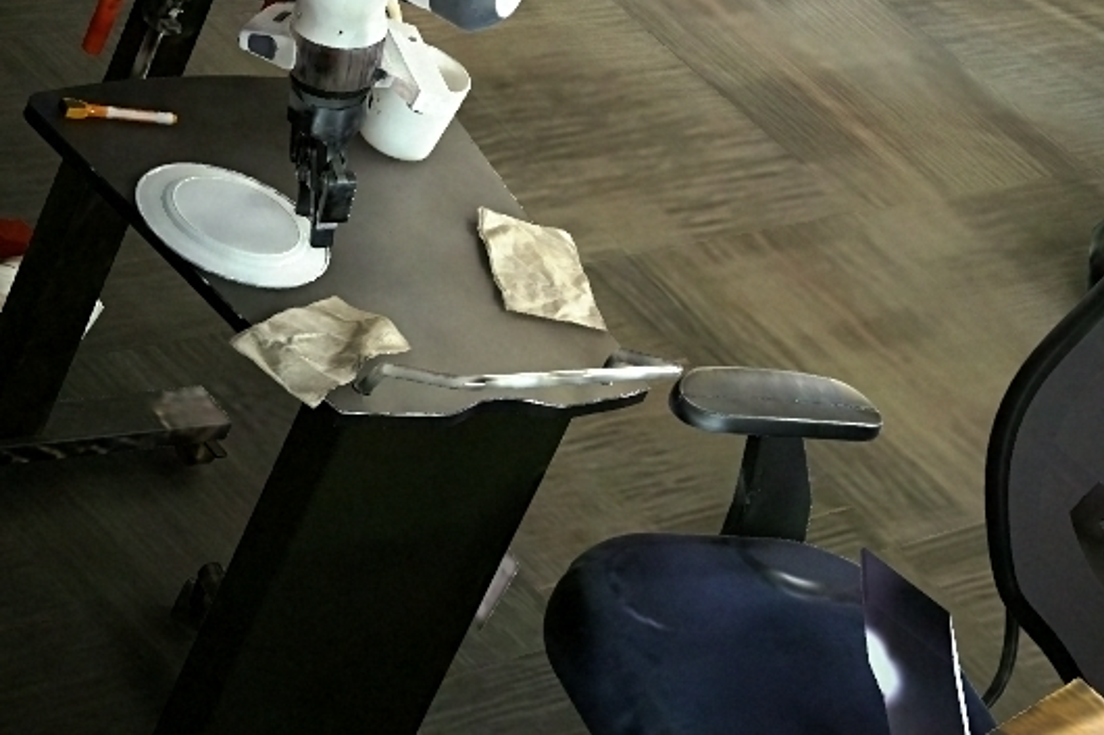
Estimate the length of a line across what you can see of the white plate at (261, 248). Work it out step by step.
Actual size ≈ 18.9 cm
Opposite edges: (139, 179), (322, 271)
Size in pixels = √((322 − 139)² + (271 − 179)²) = 205 px
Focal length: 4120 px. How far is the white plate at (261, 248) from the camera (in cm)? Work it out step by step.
Depth = focal length × actual size ÷ size in pixels = 4120 × 18.9 ÷ 205 = 379.8 cm
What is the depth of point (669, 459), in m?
5.22
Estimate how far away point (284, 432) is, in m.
4.90
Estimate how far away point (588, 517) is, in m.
5.02
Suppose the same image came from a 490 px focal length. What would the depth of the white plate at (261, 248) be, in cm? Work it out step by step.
Depth = focal length × actual size ÷ size in pixels = 490 × 18.9 ÷ 205 = 45.2 cm
